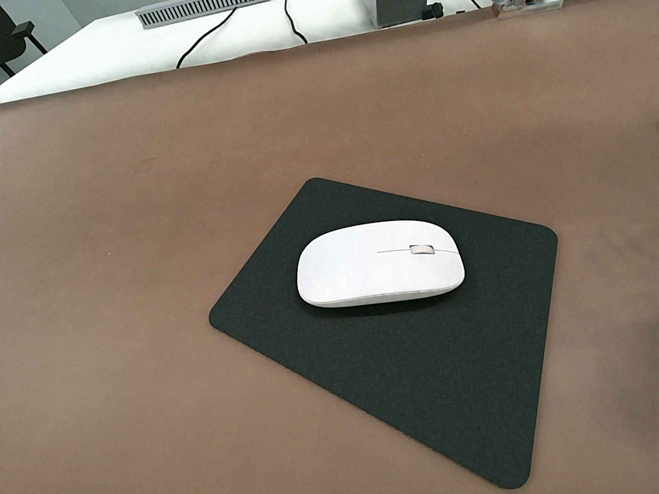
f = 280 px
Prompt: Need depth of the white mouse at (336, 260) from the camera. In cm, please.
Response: roughly 19.1cm

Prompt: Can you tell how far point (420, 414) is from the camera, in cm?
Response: roughly 15.2cm

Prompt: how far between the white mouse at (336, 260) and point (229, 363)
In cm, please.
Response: roughly 9.9cm

